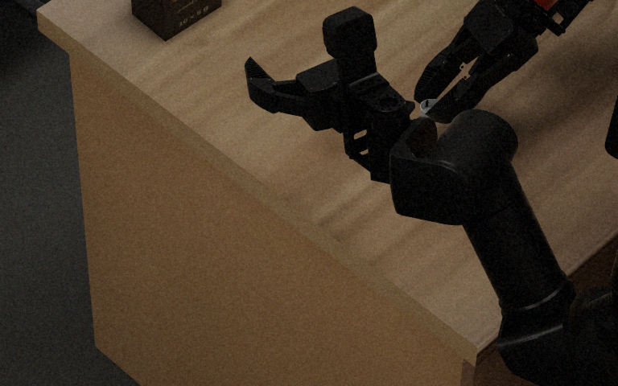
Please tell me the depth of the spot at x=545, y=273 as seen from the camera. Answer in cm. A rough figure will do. 239 centimetres
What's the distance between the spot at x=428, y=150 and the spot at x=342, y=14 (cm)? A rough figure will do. 17 centimetres
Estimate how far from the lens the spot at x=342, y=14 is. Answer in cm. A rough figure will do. 237 centimetres
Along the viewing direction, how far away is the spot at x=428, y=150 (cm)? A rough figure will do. 239 centimetres
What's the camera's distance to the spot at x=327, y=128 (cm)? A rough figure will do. 247 centimetres
